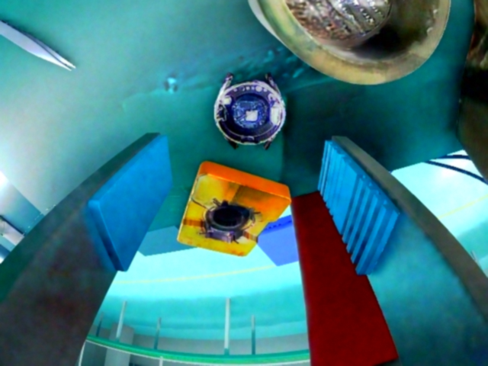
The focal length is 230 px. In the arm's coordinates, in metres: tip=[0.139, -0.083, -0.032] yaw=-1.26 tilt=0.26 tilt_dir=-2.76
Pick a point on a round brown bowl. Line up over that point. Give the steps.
Round brown bowl: at (412, 30)
Spot straight below the gripper: (245, 101)
Offset right in the picture ≈ 0.080 m
Offset up in the picture ≈ 0.056 m
Picture right, in the arm's axes = (cos(yaw), sin(yaw)) = (cos(-1.26), sin(-1.26)) = (0.306, -0.952)
Picture up, in the arm's axes = (-sin(yaw), cos(yaw)) = (0.952, 0.306)
Move = offset right × picture right + offset up × picture up = 0.080 × (0.306, -0.952) + 0.056 × (0.952, 0.306) = (0.078, -0.059) m
Goal = tip + move = (0.139, -0.083) + (0.078, -0.059) = (0.217, -0.142) m
Distance to move = √(0.078² + (-0.059)²) = 0.098 m
Lined up already (within 0.02 m)? 0.098 ≥ 0.02, so no
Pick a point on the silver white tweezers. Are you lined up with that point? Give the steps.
Silver white tweezers: at (33, 43)
Spot straight below the gripper: (245, 101)
Offset right in the picture ≈ -0.139 m
Offset up in the picture ≈ 0.060 m
Picture right, in the arm's axes = (cos(yaw), sin(yaw)) = (cos(-1.26), sin(-1.26)) = (0.306, -0.952)
Picture up, in the arm's axes = (-sin(yaw), cos(yaw)) = (0.952, 0.306)
Move = offset right × picture right + offset up × picture up = -0.139 × (0.306, -0.952) + 0.060 × (0.952, 0.306) = (0.015, 0.151) m
Goal = tip + move = (0.139, -0.083) + (0.015, 0.151) = (0.154, 0.068) m
Distance to move = √(0.015² + 0.151²) = 0.152 m
Lined up (within 0.02 m)? 0.152 ≥ 0.02, so no
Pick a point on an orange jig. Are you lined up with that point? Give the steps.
Orange jig: at (213, 219)
Spot straight below the gripper: (245, 101)
Offset right in the picture ≈ -0.027 m
Offset up in the picture ≈ -0.108 m
Picture right, in the arm's axes = (cos(yaw), sin(yaw)) = (cos(-1.26), sin(-1.26)) = (0.306, -0.952)
Picture up, in the arm's axes = (-sin(yaw), cos(yaw)) = (0.952, 0.306)
Move = offset right × picture right + offset up × picture up = -0.027 × (0.306, -0.952) + (-0.108) × (0.952, 0.306) = (-0.111, -0.007) m
Goal = tip + move = (0.139, -0.083) + (-0.111, -0.007) = (0.028, -0.090) m
Distance to move = √((-0.111)² + (-0.007)²) = 0.111 m
Lined up (within 0.02 m)? 0.111 ≥ 0.02, so no
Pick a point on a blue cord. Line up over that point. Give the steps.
Blue cord: at (470, 174)
Spot straight below the gripper: (245, 101)
Offset right in the picture ≈ 0.252 m
Offset up in the picture ≈ -0.055 m
Picture right, in the arm's axes = (cos(yaw), sin(yaw)) = (cos(-1.26), sin(-1.26)) = (0.306, -0.952)
Picture up, in the arm's axes = (-sin(yaw), cos(yaw)) = (0.952, 0.306)
Move = offset right × picture right + offset up × picture up = 0.252 × (0.306, -0.952) + (-0.055) × (0.952, 0.306) = (0.025, -0.257) m
Goal = tip + move = (0.139, -0.083) + (0.025, -0.257) = (0.164, -0.340) m
Distance to move = √(0.025² + (-0.257)²) = 0.258 m
Lined up already (within 0.02 m)? 0.258 ≥ 0.02, so no
